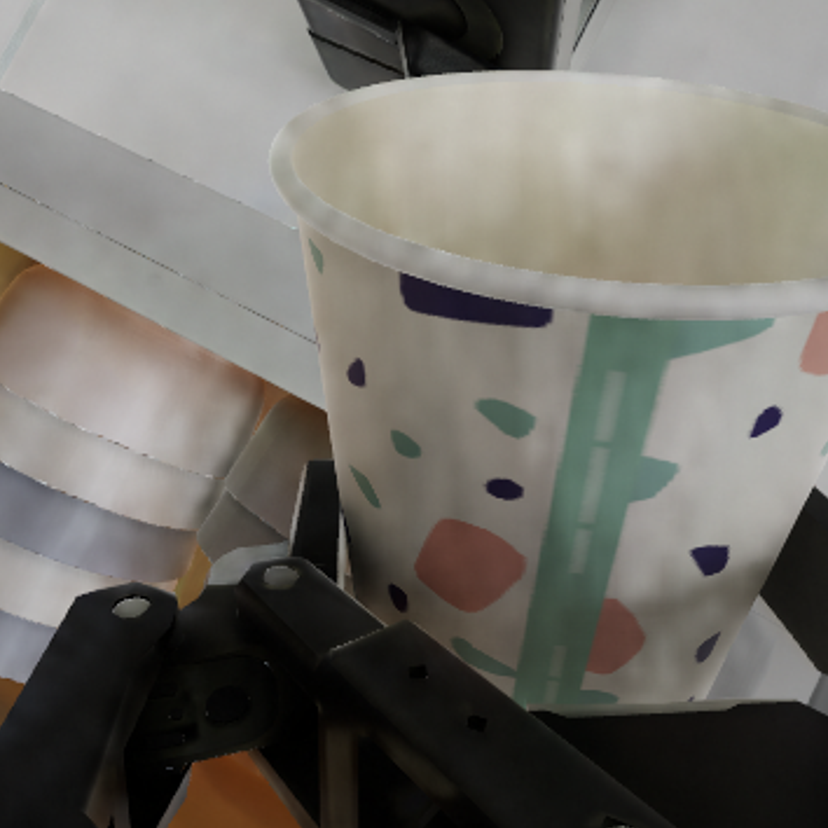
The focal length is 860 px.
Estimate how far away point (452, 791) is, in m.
0.08
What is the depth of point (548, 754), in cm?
7.7
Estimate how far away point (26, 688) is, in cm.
9.2
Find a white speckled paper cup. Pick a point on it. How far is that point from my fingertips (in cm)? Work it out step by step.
Where the fingertips would meet: at (523, 487), depth ~ 16.9 cm
White speckled paper cup: at (562, 426), depth ~ 9.2 cm
Ahead = object depth - fingertip depth = 9.2 - 16.9 = -7.7 cm
Right of the fingertips ~ -0.8 cm
Down from the fingertips ~ -1.9 cm
Straight-line distance = sqrt(ahead**2 + right**2 + down**2) = sqrt((-7.7)**2 + (-0.8)**2 + (-1.9)**2) = 8.0 cm
